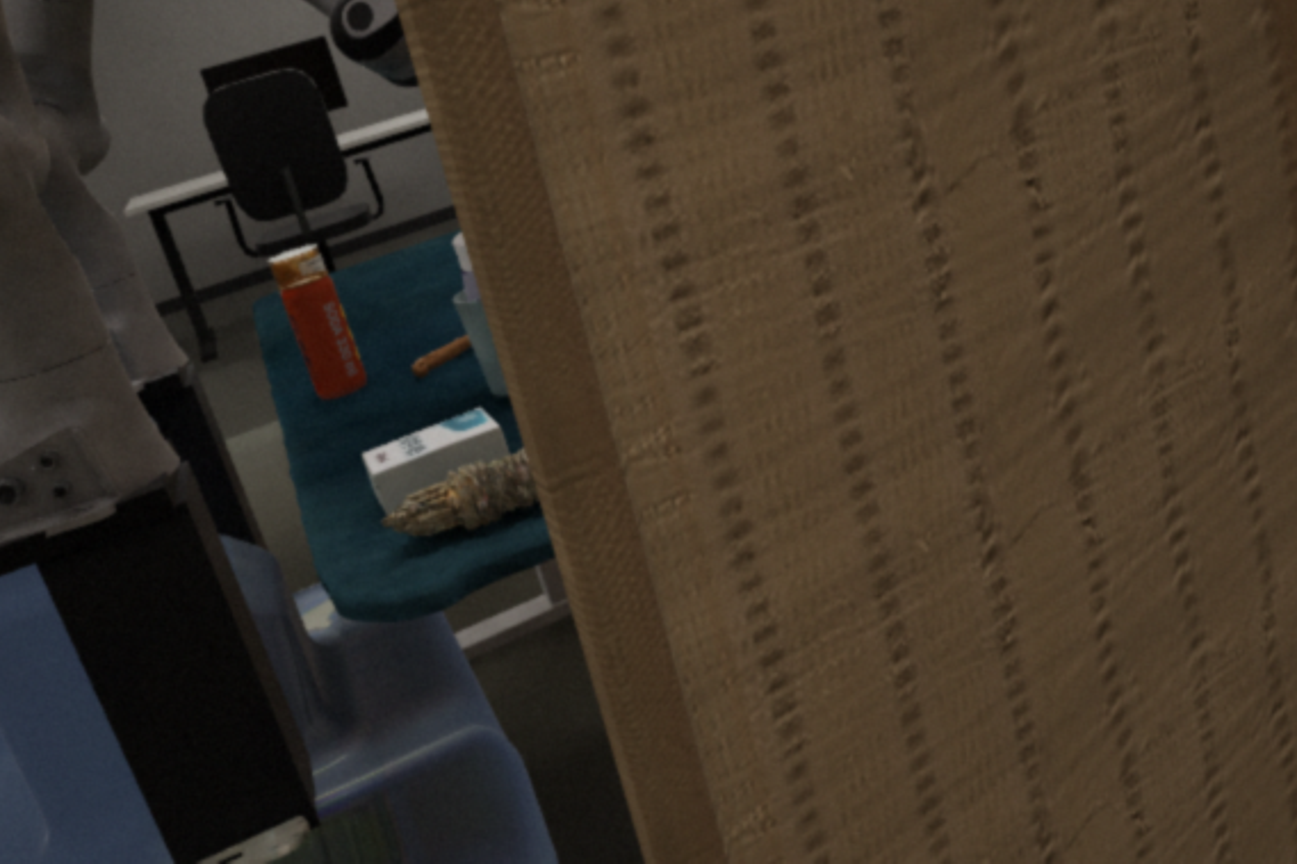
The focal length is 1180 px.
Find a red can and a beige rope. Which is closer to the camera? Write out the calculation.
Red can: pixel (340, 370), depth ≈ 131.4 cm
Beige rope: pixel (493, 482), depth ≈ 86.3 cm
Comparison: 86.3 < 131.4
Closer to the camera: beige rope
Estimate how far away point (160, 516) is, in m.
1.122
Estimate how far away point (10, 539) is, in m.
1.073
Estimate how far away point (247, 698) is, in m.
1.181
